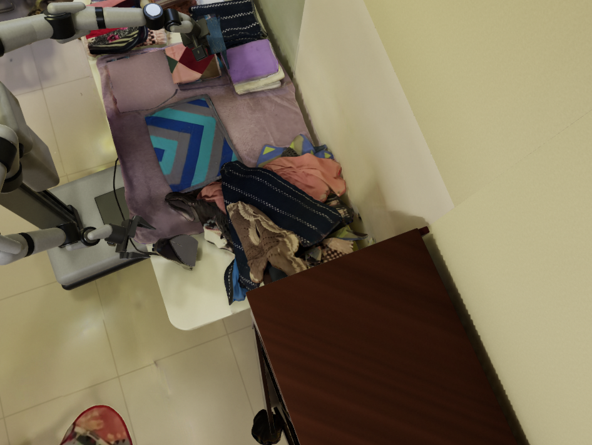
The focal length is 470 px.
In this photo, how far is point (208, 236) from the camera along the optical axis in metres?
1.697

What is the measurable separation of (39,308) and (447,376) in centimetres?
202.2

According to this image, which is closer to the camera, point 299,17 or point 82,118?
point 299,17

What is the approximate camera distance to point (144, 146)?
1802 millimetres

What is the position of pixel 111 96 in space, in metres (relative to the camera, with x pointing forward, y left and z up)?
(1.841, 0.722, 0.492)

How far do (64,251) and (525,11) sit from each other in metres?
2.109

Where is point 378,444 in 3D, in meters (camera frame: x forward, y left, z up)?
(1.003, -0.175, -0.468)

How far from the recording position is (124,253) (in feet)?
4.861

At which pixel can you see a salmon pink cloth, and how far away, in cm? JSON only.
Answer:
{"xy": [306, 172], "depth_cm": 170.4}

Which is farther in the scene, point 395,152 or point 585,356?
point 395,152

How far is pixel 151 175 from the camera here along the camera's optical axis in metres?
1.773

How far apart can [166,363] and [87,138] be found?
1.274 metres

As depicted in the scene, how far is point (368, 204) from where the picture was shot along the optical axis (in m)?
1.584

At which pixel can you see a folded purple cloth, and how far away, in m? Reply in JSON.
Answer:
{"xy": [240, 57], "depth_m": 1.868}

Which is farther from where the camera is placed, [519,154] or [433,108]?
[433,108]

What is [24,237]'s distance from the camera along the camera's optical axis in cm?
119.7

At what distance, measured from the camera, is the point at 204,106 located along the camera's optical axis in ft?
6.100

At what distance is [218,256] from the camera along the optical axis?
1723mm

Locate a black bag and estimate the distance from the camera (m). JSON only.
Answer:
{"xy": [268, 440], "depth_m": 1.648}

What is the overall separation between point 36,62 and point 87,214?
1.057 metres
